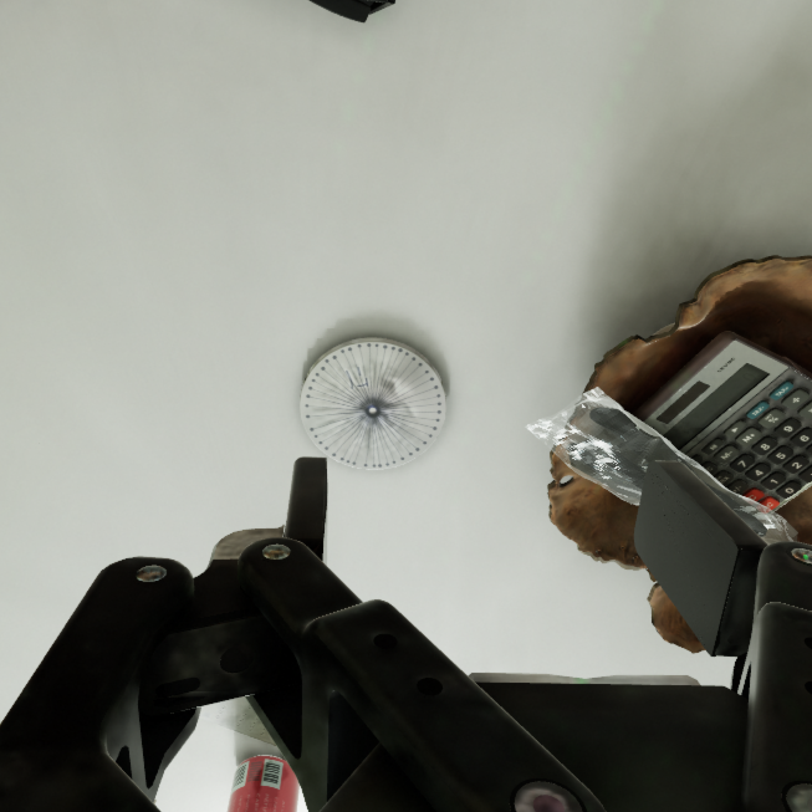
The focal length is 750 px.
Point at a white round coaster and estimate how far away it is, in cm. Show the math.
Position in the image: (338, 397)
Endpoints: (299, 404), (446, 404)
Span in pixels = 446 - 299 = 147 px
Actual span: about 10.2 cm
Depth = focal length * actual span / span in pixels = 750 * 10.2 / 147 = 52.0 cm
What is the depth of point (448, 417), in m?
0.537
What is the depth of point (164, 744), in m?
0.110
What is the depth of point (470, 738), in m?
0.076
